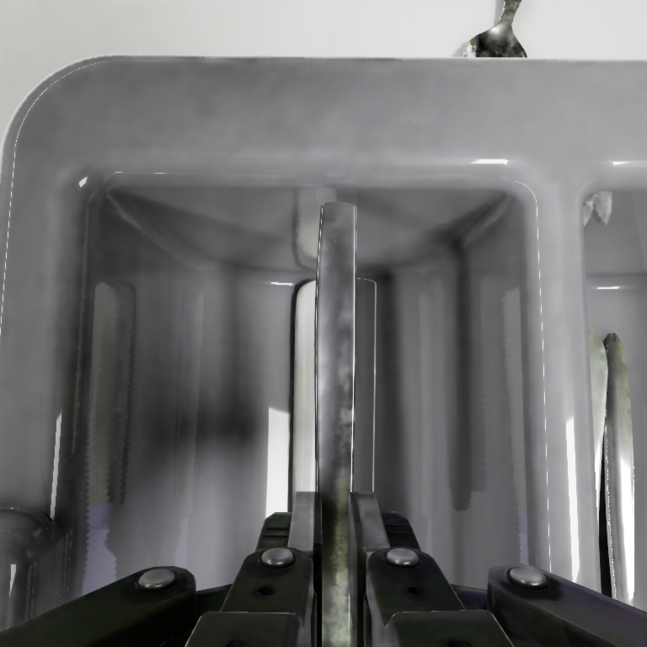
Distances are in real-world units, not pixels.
the point at (157,580) ↔ the point at (13,433) distance = 2.5in.
greater camera distance (the point at (194,283), the point at (141,109)) = The point at (194,283).
the point at (13,433) z distance from camera = 4.4in.
the point at (475,585) depth from viewpoint = 5.7in.
the point at (315,551) camera range = 3.5in.
distance camera to the point at (347,451) = 4.8in.
